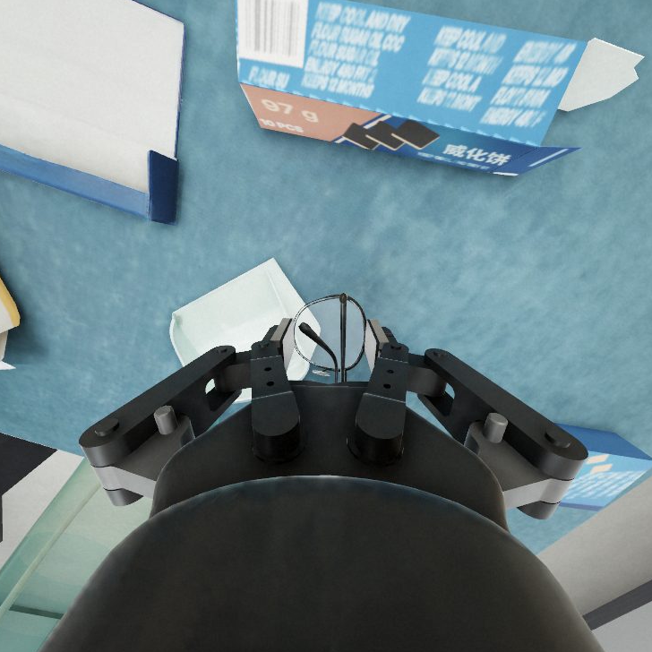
(1) Measure the surface at (608, 170) to the black eyeglasses at (319, 323), straight line. I need it in mm. Digits only.
Solution: 294
(2) Measure the surface at (413, 99) to the surface at (56, 223), straight line. I need it in mm. Digits only.
Solution: 320
(3) Measure the surface at (383, 348) to the surface at (277, 382), straight line. I need it in mm. Digits only.
Solution: 55
(4) Measure the surface at (599, 388) to the surface at (514, 171), straight line. I need it in mm. Digits only.
Solution: 296
(5) Estimate depth: the black eyeglasses at (319, 323). I need it in mm. Digits only.
Solution: 156
(6) I'm trying to tell which is farther from the camera, the surface at (413, 99) or the surface at (608, 170).
Solution: surface at (608, 170)
